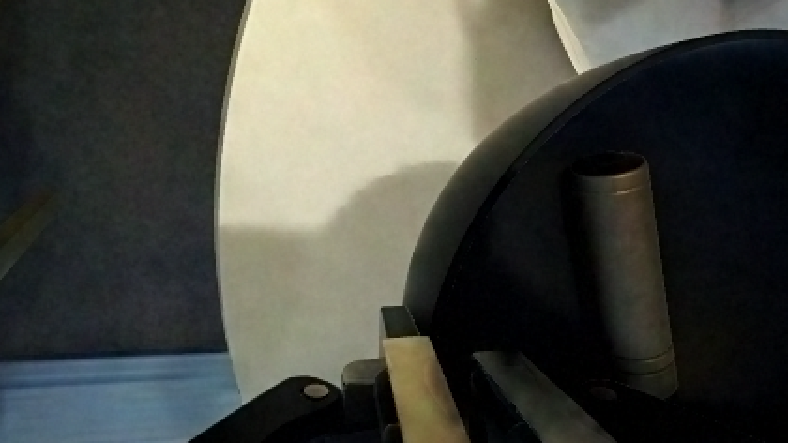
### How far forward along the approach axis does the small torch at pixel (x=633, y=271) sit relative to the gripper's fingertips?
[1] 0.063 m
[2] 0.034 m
[2] 0.034 m

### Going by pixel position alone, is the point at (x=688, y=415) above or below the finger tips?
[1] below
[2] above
[1] below

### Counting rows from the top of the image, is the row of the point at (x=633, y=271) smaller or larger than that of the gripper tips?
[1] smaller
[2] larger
[1] smaller

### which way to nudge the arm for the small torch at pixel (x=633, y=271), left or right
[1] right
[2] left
[1] right

